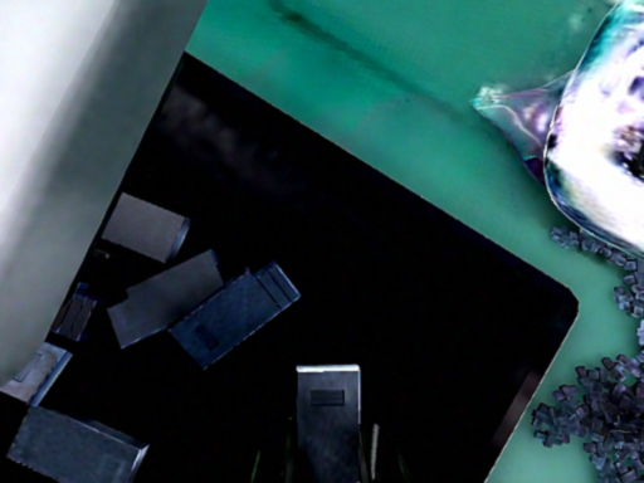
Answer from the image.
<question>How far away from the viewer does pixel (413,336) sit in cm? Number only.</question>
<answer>14.2</answer>
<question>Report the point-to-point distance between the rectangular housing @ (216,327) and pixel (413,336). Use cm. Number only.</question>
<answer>6.8</answer>
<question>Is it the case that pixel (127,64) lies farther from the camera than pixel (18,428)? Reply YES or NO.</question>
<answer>NO</answer>
